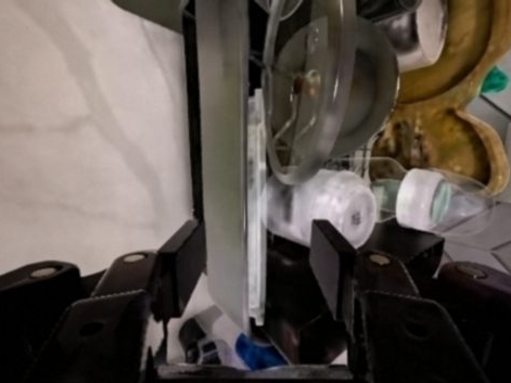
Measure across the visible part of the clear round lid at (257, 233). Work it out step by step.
Real size ≈ 12.3 cm
Opposite edges: (257, 88), (257, 325)
Size in pixels = 325 − 88 = 237 px
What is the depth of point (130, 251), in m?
0.242
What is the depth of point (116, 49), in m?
0.213
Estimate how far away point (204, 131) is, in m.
0.196
